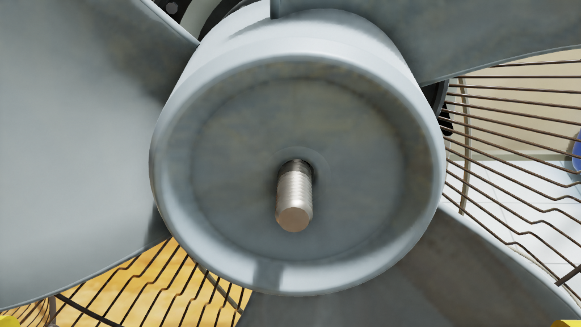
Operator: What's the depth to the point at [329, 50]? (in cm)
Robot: 10.3 cm
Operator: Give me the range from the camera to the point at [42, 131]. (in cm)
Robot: 14.6 cm
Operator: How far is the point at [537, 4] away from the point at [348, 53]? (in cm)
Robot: 6.1 cm
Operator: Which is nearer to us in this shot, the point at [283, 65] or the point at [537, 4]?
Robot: the point at [283, 65]
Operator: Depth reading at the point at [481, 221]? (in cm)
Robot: 178.2 cm
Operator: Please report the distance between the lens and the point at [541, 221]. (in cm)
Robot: 22.1 cm
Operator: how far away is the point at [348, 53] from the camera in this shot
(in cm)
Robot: 10.4 cm
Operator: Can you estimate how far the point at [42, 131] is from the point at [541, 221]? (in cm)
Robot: 19.2 cm
